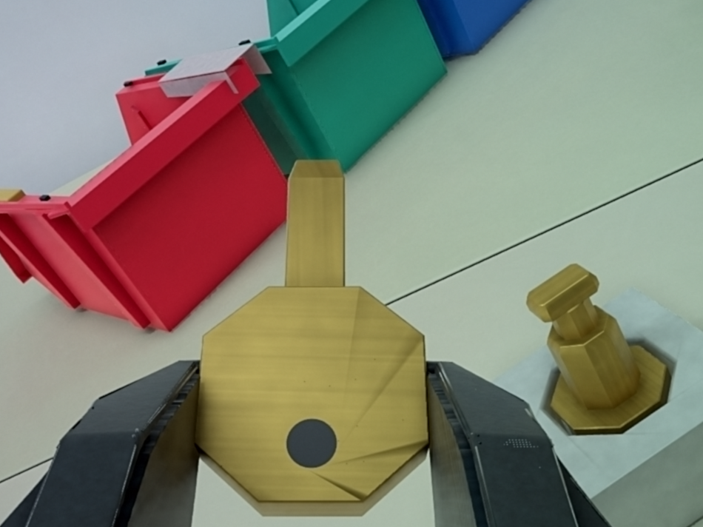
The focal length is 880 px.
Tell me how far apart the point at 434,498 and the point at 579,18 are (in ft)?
1.326

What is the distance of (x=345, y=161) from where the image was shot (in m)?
0.446

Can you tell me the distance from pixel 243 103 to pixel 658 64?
208 mm

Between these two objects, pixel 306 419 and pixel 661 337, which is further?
pixel 661 337

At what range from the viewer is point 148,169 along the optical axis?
1.213 ft

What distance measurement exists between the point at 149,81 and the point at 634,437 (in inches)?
13.81

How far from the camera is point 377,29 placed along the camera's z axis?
0.451 meters

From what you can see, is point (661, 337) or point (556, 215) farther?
point (556, 215)

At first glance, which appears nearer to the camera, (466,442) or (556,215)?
(466,442)

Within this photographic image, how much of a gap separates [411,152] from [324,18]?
75mm

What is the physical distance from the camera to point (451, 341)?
11.44 inches

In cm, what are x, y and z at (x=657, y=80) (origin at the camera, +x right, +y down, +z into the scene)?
(12.7, -7.6, 36.4)

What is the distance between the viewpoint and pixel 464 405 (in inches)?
3.60

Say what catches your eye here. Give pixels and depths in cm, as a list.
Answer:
- key [342, 425]: 10.5 cm
- red bin [118, 254]: 37.8 cm

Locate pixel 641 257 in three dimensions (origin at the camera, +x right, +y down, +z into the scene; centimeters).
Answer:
(9.1, -0.2, 27.7)

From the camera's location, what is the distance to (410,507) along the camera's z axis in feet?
0.787

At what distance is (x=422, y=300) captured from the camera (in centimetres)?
31.9

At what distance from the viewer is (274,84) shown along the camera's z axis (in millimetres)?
430
